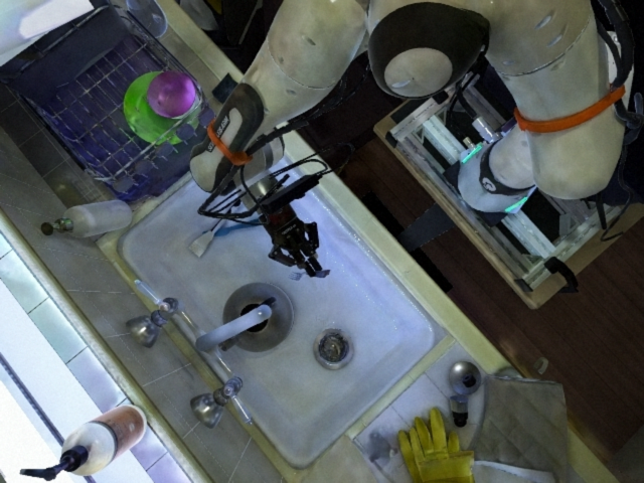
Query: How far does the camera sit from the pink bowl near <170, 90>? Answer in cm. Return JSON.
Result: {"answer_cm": 92}
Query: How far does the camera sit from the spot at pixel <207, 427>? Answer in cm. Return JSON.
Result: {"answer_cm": 74}
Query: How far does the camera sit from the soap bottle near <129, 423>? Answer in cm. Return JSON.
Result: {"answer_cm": 57}
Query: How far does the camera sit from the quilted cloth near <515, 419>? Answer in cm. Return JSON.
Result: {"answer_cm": 86}
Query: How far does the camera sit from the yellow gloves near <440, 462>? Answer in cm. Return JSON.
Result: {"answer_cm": 84}
